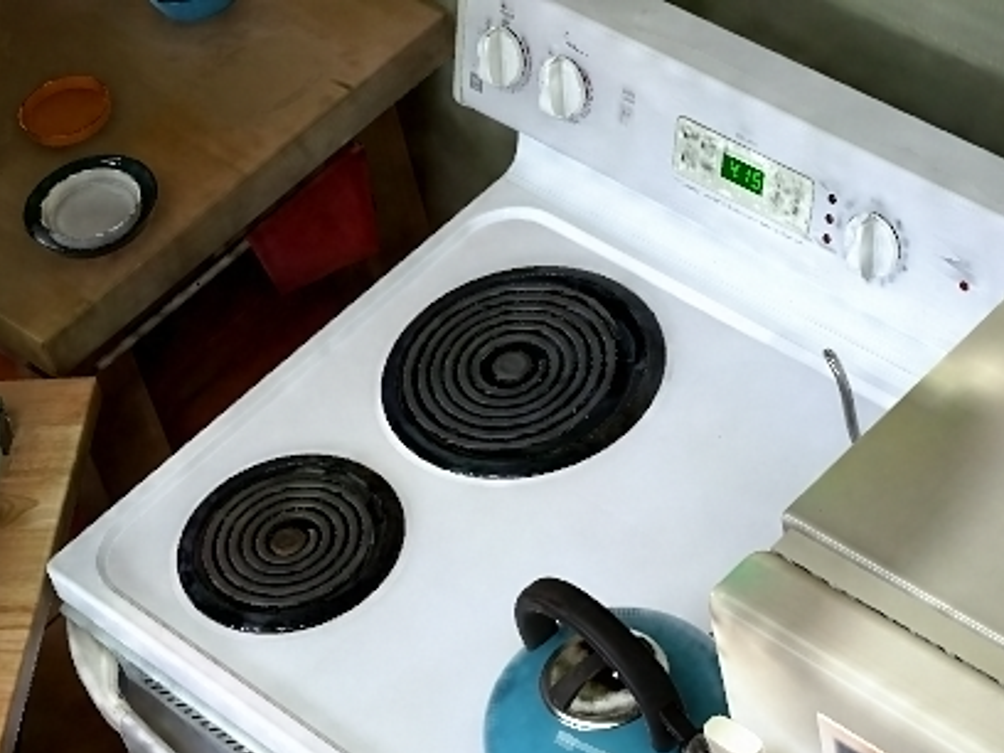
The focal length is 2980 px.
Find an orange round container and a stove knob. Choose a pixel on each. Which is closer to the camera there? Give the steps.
Orange round container: pixel (82, 116), depth ≈ 286.8 cm
Stove knob: pixel (562, 97), depth ≈ 250.0 cm
Comparison: 250.0 < 286.8
Closer to the camera: stove knob
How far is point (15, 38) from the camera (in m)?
2.973
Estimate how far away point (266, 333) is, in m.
3.144
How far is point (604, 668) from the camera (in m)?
2.144
